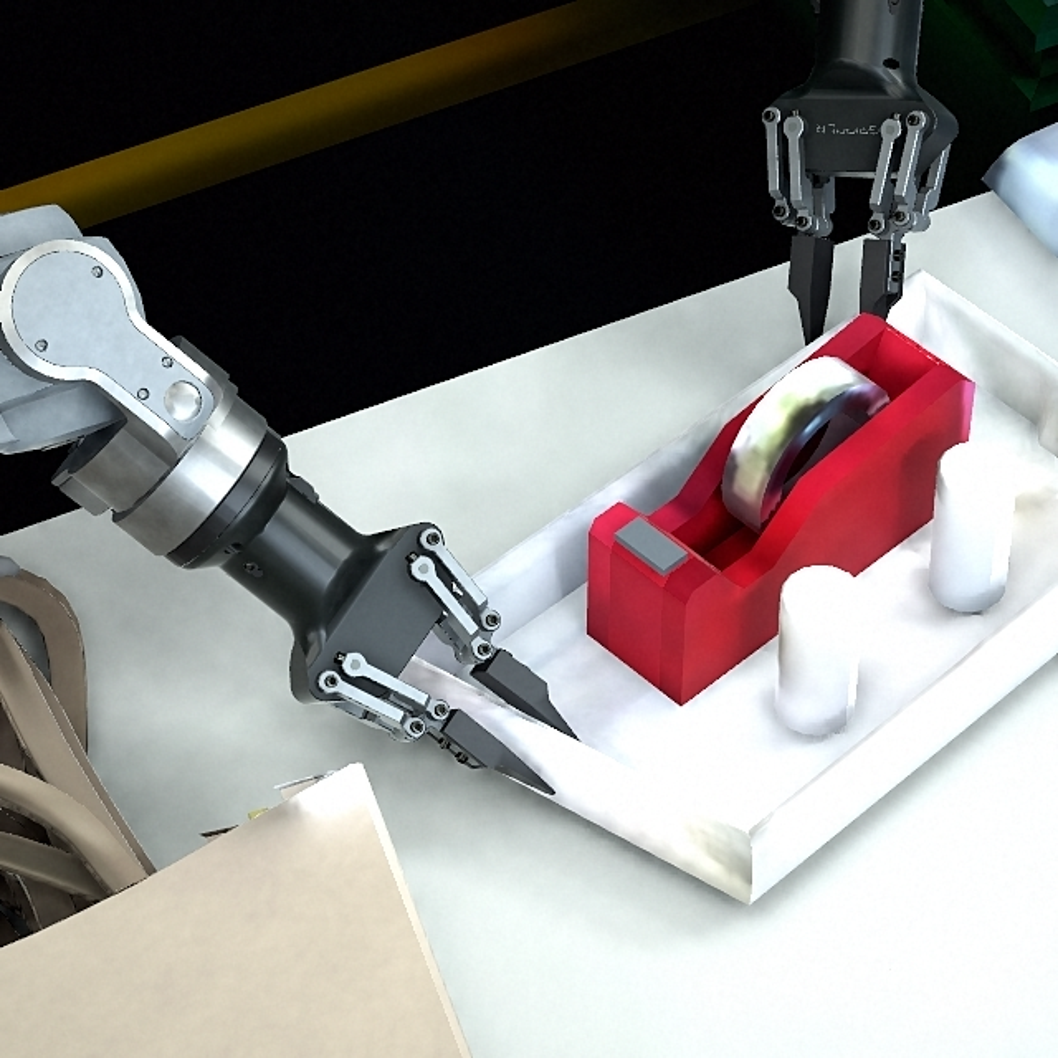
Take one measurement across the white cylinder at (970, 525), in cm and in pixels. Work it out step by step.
Physical span ≈ 3.5 cm
Opposite edges: (932, 523), (1011, 529)
Span in pixels = √((1011 - 932)² + (529 - 523)²) = 79 px
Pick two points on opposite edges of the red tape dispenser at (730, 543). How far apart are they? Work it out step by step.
Physical span ≈ 20.3 cm
Opposite edges: (600, 644), (956, 370)
Span in pixels = √((956 - 600)² + (644 - 370)²) = 449 px
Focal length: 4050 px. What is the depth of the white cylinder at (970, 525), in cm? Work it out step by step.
Depth = focal length × physical span / span in pixels = 4050 × 3.5 / 79 = 179.4 cm
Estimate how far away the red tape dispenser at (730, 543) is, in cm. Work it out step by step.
Depth = focal length × physical span / span in pixels = 4050 × 20.3 / 449 = 183.1 cm
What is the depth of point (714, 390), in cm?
195.6
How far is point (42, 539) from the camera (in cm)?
190.4
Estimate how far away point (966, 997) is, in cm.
170.8
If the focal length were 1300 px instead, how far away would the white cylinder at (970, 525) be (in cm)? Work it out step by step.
Depth = focal length × physical span / span in pixels = 1300 × 3.5 / 79 = 57.6 cm
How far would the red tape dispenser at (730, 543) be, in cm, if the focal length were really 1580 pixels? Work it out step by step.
Depth = focal length × physical span / span in pixels = 1580 × 20.3 / 449 = 71.4 cm
